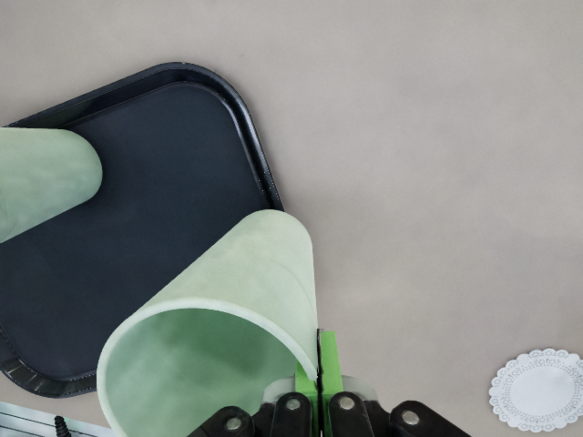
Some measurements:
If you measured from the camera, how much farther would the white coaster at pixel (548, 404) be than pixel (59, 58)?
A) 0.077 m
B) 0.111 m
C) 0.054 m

C

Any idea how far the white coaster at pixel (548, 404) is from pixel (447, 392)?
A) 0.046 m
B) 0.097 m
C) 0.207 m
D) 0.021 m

B

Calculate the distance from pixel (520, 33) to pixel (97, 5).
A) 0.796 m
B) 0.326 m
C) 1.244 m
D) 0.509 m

B

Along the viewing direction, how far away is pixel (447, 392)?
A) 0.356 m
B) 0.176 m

A

